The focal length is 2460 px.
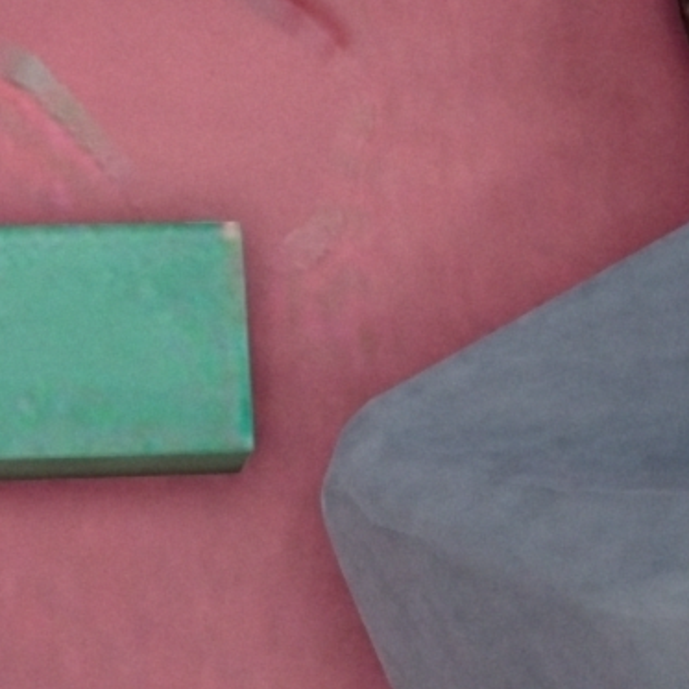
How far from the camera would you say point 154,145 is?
12.39 inches

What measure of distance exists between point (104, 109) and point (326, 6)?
33 mm

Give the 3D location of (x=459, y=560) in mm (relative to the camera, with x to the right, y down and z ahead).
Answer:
(10, 18, 207)

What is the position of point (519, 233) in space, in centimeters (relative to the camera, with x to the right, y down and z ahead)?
(2.3, -1.4, 32.0)

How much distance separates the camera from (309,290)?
31.3 cm

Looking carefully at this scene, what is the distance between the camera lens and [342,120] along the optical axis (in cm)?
32.0

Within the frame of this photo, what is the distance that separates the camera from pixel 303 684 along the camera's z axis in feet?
0.986

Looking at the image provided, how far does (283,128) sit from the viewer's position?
0.318 m

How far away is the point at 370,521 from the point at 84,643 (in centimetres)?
8.6

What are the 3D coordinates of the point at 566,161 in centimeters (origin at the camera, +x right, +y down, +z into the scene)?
(2.9, -2.4, 32.3)

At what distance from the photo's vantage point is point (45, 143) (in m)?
0.313

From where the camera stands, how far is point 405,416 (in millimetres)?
233

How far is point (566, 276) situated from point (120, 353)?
0.062 meters

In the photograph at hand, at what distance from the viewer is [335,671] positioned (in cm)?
30.1

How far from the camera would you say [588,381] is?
22.7 cm
